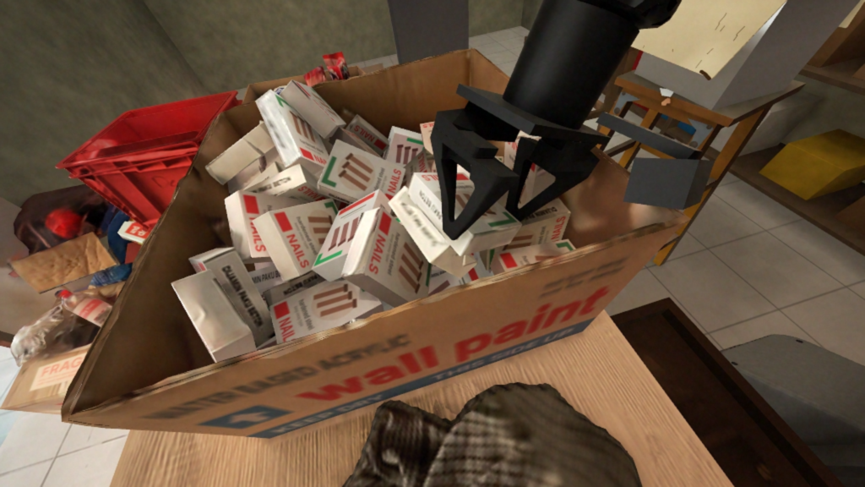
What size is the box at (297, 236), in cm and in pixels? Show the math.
Physical size ≈ 8.3 cm
Edge pixels: (268, 251), (335, 218)
Apparent size = √((335 − 268)² + (251 − 218)²) = 75 px
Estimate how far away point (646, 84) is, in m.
0.73
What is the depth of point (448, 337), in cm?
21.5
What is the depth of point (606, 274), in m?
0.21
